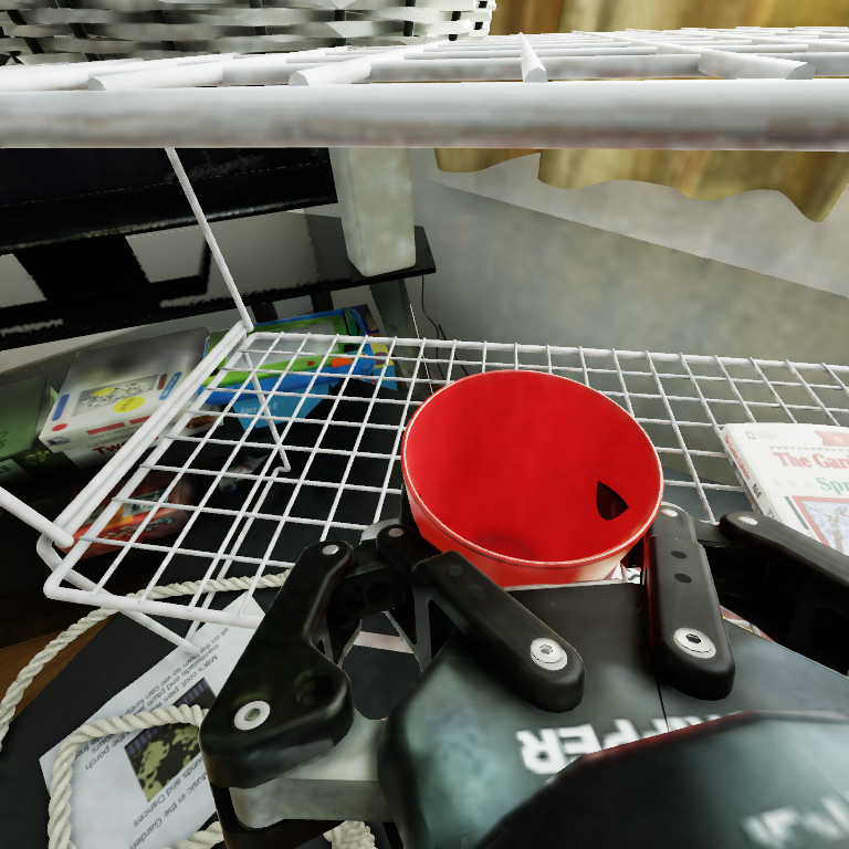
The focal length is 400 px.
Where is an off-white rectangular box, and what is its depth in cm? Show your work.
Position in the image: (374, 248)
Edges: (340, 212), (412, 207)
Apparent size = √((412 − 340)² + (212 − 207)²) = 72 px
Physical size ≈ 11.8 cm
Distance = focal length × physical size / apparent size = 400 × 11.8 / 72 = 65.6 cm
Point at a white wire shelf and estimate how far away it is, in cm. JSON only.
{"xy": [325, 111], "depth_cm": 4.7}
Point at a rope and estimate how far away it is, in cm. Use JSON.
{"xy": [7, 709], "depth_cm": 32.9}
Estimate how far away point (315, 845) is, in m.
0.275
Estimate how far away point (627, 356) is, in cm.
34.2
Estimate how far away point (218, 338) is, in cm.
81.8
